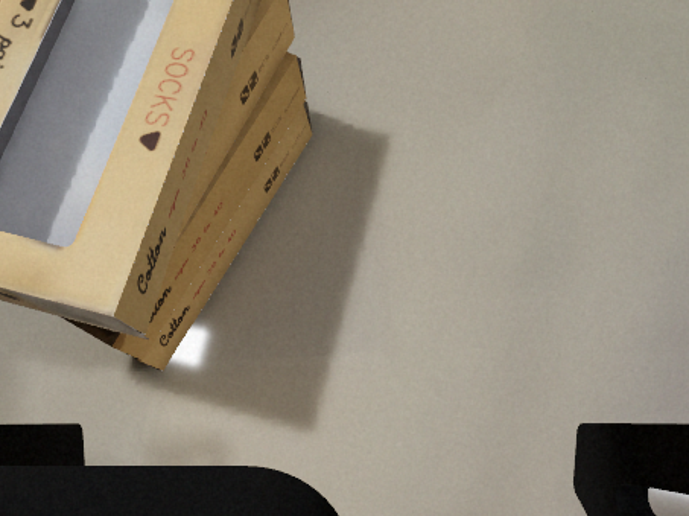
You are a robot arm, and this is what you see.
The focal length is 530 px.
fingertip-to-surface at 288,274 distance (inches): 9
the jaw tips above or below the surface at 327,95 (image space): below
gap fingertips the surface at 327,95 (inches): 12
